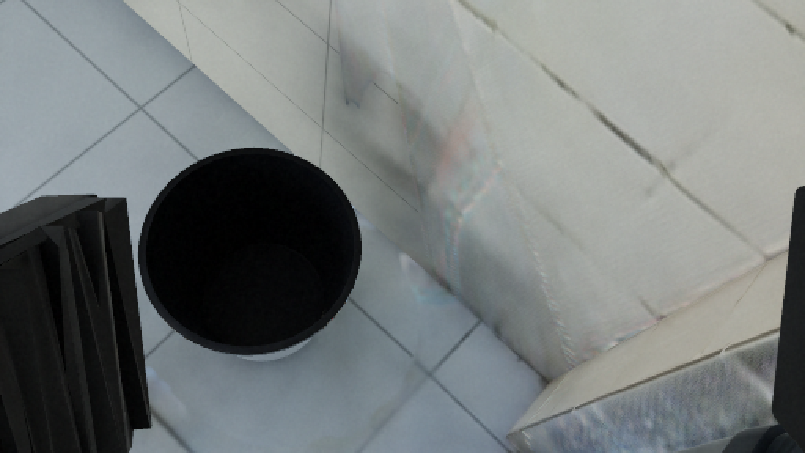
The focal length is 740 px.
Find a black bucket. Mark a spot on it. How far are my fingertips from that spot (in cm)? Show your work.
Where the fingertips would meet: at (452, 310), depth ≈ 8.3 cm
Black bucket: at (213, 268), depth ≈ 131.3 cm
Ahead = object depth − fingertip depth = 131.3 − 8.3 = 123.0 cm
Right of the fingertips ≈ -34.3 cm
Down from the fingertips ≈ 6.5 cm
Total distance = √(ahead² + right² + down²) = √(123.0² + (-34.3)² + 6.5²) = 127.9 cm
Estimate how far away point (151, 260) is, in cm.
104.6
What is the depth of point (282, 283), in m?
1.326
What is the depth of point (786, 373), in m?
0.080
